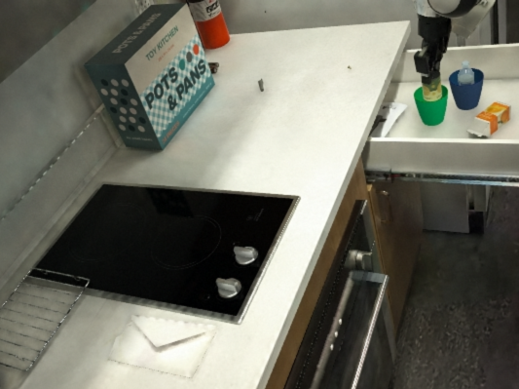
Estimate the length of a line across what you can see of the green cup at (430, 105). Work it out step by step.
Physical size ≈ 6.8 cm
Endpoints: (417, 105), (446, 105)
Size in pixels = 446 - 417 = 29 px
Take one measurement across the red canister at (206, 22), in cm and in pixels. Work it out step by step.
Physical size ≈ 8.2 cm
Endpoints: (196, 26), (222, 16)
Size in pixels = √((222 - 196)² + (26 - 16)²) = 28 px
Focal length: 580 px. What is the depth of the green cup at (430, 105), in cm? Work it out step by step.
Distance from the camera = focal length · physical size / size in pixels = 580 · 6.8 / 29 = 136.0 cm
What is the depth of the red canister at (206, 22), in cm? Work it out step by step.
Distance from the camera = focal length · physical size / size in pixels = 580 · 8.2 / 28 = 169.9 cm
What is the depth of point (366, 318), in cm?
130.8
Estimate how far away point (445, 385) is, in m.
1.661
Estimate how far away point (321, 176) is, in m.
1.139
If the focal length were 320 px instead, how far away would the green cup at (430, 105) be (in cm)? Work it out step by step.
Distance from the camera = focal length · physical size / size in pixels = 320 · 6.8 / 29 = 75.0 cm
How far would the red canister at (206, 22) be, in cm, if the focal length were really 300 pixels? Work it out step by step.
Distance from the camera = focal length · physical size / size in pixels = 300 · 8.2 / 28 = 87.9 cm
